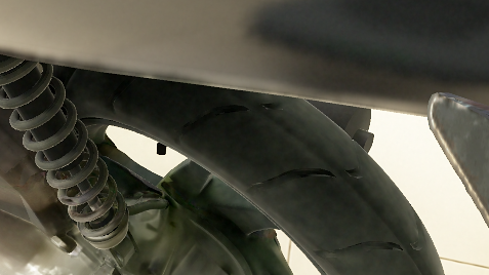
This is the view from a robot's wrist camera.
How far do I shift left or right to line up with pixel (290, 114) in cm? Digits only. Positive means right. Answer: +9.2
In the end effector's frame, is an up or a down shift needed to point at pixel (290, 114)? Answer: down
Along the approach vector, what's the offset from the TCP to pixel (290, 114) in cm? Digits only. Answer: 28.2
